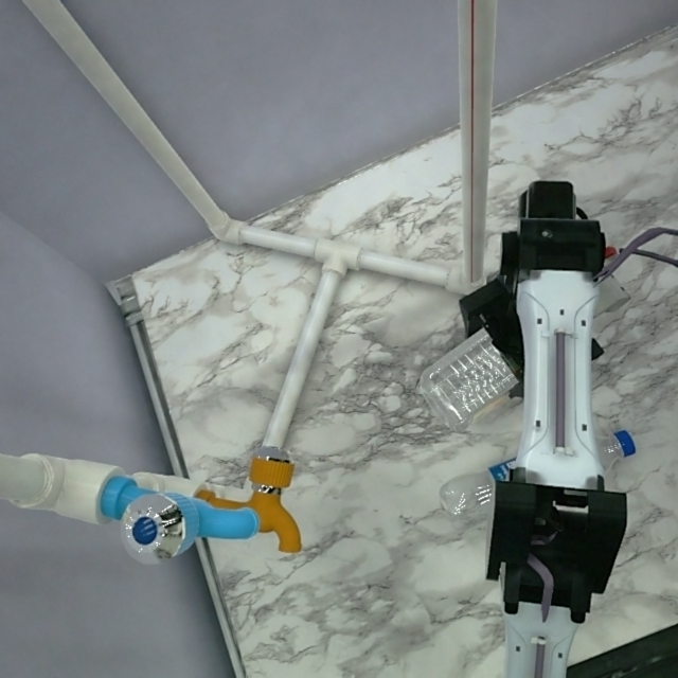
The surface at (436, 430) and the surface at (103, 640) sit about 449mm from each other.
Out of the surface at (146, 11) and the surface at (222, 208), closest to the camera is the surface at (146, 11).
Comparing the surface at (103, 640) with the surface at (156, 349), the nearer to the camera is the surface at (103, 640).
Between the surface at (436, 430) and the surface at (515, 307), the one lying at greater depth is the surface at (436, 430).
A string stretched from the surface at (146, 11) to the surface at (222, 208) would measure 351mm.
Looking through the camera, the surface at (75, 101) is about 694mm away.
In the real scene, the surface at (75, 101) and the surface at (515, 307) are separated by 512mm, point to point.
